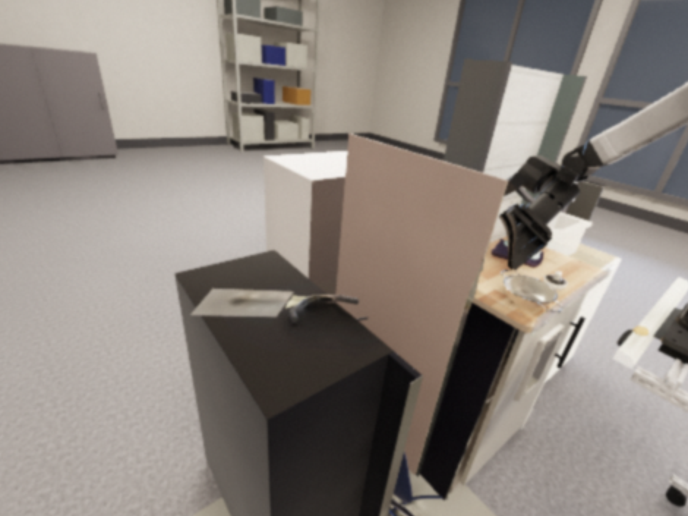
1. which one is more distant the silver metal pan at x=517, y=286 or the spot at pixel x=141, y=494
spot at pixel x=141, y=494
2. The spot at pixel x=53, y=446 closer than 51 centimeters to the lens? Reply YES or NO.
NO
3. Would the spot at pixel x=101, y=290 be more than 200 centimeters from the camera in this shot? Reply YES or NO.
NO
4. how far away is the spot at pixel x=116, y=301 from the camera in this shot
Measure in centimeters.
155.7
